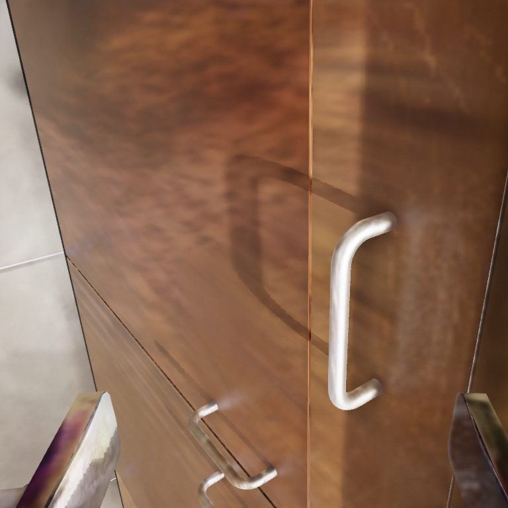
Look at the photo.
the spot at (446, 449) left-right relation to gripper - right
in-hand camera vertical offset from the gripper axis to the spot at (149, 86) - up by 3.1 cm
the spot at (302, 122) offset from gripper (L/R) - right by 0.7 cm
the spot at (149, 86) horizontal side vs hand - left
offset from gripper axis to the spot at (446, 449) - right by 7.6 cm / down by 10.0 cm
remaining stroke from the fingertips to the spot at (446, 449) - 6.9 cm
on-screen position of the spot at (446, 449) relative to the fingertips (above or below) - below
